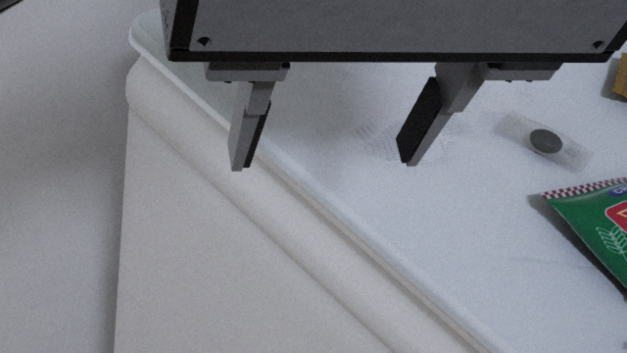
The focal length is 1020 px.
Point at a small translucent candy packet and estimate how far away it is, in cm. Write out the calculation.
Location: (542, 134)
Edges: (503, 119), (588, 162)
Size in pixels = √((588 - 503)² + (162 - 119)²) = 95 px
Actual size ≈ 5.7 cm
Distance = focal length · actual size / size in pixels = 1020 · 5.7 / 95 = 61.2 cm
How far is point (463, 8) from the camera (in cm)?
31.1
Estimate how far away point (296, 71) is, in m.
0.643
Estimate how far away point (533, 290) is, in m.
0.530
